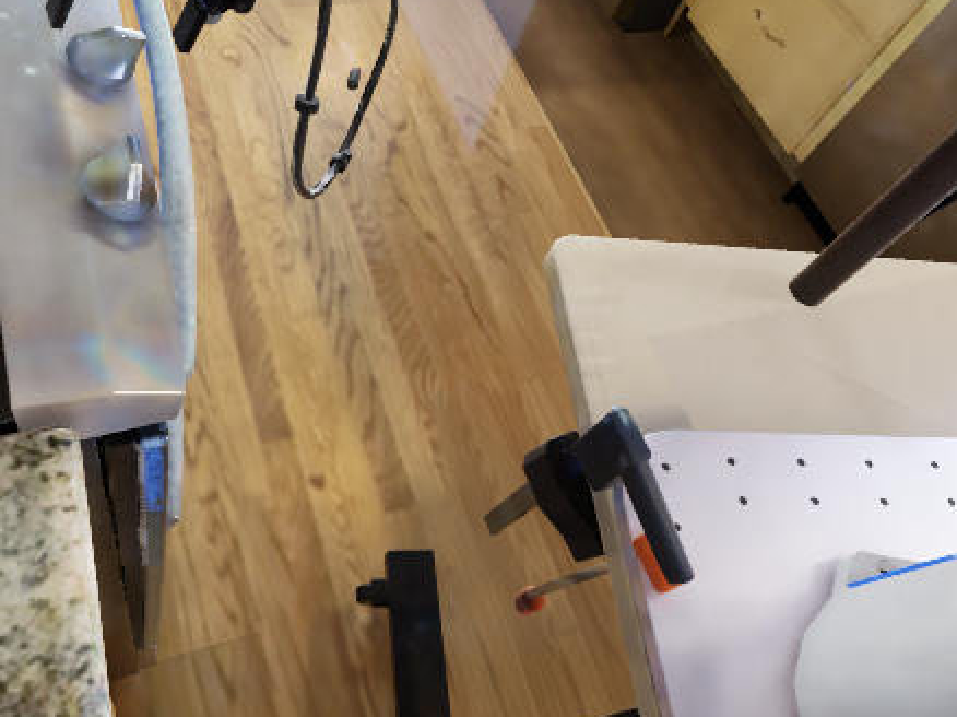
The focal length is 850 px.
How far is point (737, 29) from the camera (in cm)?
198.6
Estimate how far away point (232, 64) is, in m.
1.894
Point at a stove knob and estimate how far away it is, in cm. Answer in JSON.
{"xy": [110, 55], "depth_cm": 57.7}
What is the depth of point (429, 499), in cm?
140.4
